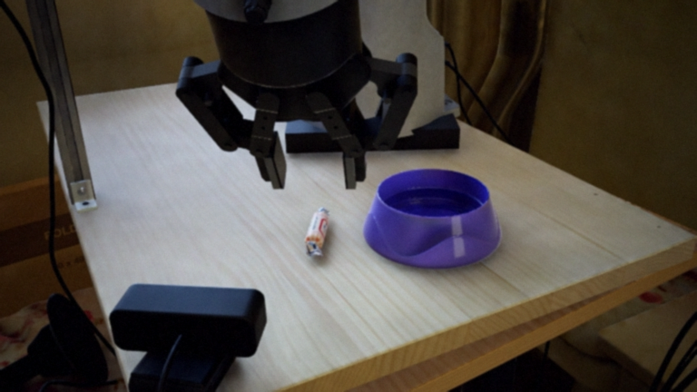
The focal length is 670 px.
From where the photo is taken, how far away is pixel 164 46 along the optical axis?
109.1 centimetres

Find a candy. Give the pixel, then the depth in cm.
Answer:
(317, 225), 50.0 cm

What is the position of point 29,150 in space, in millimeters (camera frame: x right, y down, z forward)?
(-491, -71, 1029)

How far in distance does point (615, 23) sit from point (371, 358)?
768 mm

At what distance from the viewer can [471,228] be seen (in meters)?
0.467

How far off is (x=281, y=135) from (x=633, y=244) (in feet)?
1.204

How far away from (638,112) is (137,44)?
0.768 m

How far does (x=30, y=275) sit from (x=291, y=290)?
77.3 centimetres

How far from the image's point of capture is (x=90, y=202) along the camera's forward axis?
1.863 ft

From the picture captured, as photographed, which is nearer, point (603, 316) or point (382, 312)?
point (382, 312)

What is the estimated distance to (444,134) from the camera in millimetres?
651

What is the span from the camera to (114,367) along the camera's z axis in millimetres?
745

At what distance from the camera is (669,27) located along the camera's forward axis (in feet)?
2.912

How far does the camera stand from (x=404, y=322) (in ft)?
1.357

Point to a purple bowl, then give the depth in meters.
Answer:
(428, 221), 0.461 meters

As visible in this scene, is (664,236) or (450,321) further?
(664,236)

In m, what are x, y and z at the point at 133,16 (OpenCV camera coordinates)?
(-0.336, -0.281, 1.046)

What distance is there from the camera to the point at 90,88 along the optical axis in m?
1.048

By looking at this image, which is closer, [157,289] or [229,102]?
[157,289]
